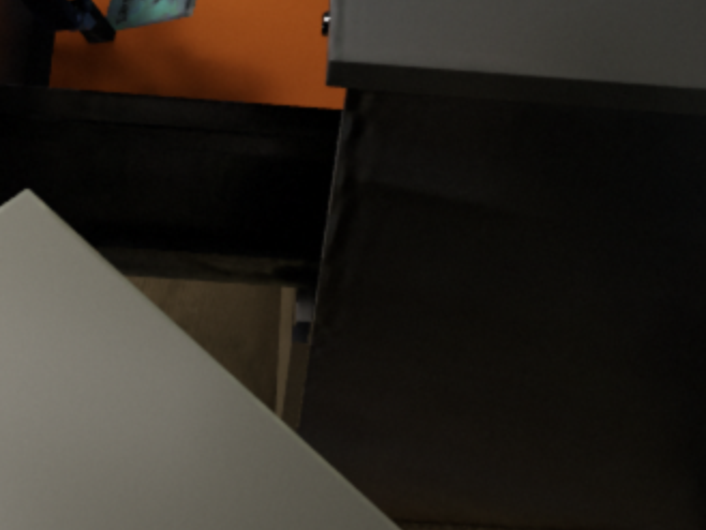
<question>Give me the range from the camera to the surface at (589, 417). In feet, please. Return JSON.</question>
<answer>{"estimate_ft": 5.9}</answer>
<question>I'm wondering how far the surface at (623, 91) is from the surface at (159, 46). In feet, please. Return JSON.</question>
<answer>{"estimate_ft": 1.3}</answer>
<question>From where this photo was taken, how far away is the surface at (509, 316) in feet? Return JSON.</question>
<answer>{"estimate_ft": 5.5}</answer>
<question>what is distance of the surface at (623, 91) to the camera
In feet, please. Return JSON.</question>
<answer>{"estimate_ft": 4.7}</answer>
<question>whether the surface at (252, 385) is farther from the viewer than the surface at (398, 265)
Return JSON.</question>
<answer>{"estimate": true}</answer>
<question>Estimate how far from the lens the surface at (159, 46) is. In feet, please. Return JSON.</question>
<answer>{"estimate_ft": 5.3}</answer>
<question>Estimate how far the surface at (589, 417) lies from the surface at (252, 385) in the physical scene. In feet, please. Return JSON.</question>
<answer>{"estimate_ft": 1.3}</answer>
